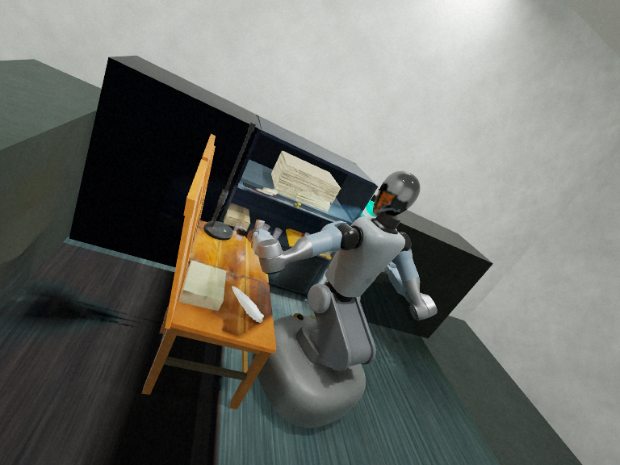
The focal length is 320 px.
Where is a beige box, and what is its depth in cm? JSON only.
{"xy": [202, 282], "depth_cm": 133.2}
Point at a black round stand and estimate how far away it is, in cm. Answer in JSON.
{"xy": [214, 226], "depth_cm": 184.1}
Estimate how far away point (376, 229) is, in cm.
138.6
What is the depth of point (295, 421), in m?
1.463
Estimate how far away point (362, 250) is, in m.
1.396
